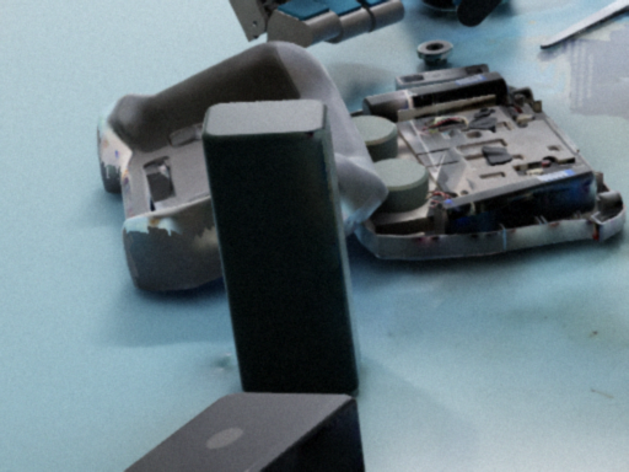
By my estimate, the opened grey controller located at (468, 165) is 110 cm from the camera.
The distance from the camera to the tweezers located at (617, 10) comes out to 129 cm.
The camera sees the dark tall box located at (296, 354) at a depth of 96 cm.
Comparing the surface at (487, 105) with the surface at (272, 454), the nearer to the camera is the surface at (272, 454).
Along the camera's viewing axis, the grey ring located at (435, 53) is 125 cm out.
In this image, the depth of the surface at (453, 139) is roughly 113 cm.
